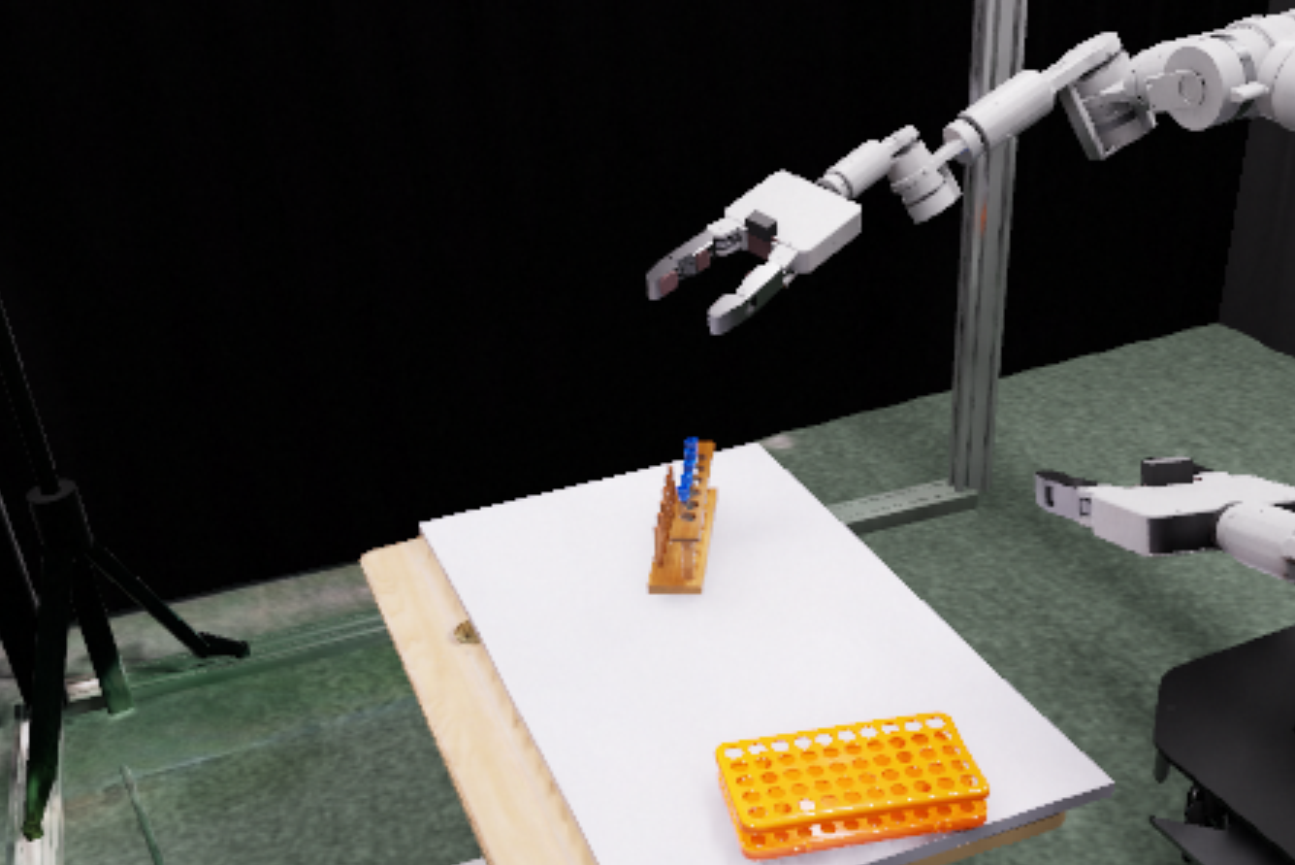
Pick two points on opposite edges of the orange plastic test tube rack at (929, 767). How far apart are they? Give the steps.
True size ≈ 24.1 cm
Edges: (724, 804), (977, 764)
Size in pixels = √((977 - 724)² + (804 - 764)²) = 256 px
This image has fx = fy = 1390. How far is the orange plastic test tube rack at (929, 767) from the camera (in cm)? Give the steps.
Distance from the camera = focal length · true size / size in pixels = 1390 · 24.1 / 256 = 130.9 cm
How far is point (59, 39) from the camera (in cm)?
234.8
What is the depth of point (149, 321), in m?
2.62
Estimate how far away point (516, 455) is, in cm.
298.1
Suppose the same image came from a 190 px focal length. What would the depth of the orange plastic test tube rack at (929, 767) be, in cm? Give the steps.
Distance from the camera = focal length · true size / size in pixels = 190 · 24.1 / 256 = 17.9 cm
